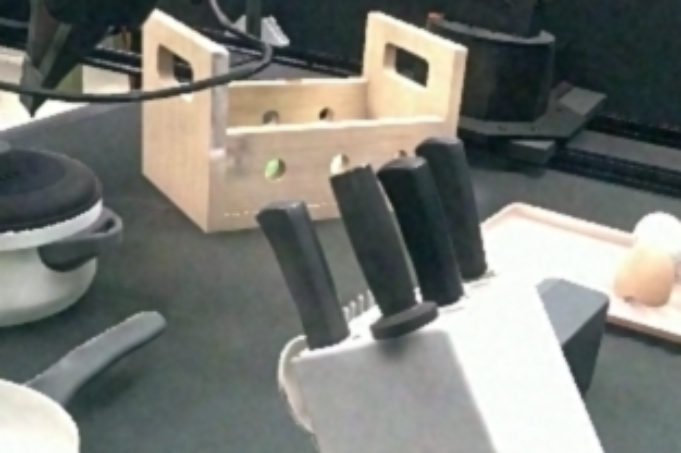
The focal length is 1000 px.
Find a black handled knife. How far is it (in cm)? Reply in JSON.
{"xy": [416, 188], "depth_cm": 33.3}
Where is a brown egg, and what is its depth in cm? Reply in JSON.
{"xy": [653, 282], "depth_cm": 66.5}
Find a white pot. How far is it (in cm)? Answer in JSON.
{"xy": [48, 279], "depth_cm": 54.5}
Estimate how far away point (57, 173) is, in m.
0.565
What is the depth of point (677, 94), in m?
1.076
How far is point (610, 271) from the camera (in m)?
0.724
